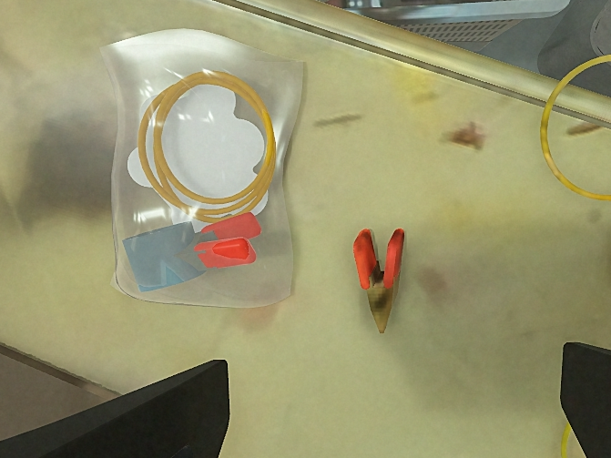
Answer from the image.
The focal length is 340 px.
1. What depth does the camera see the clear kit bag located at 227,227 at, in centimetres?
approx. 10.7 centimetres
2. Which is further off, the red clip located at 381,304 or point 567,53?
point 567,53
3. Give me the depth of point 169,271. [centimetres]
approx. 11.5 centimetres
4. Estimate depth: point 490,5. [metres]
approx. 0.410 metres
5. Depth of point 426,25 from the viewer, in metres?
approx. 0.524 metres
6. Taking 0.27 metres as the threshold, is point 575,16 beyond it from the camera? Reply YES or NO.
YES
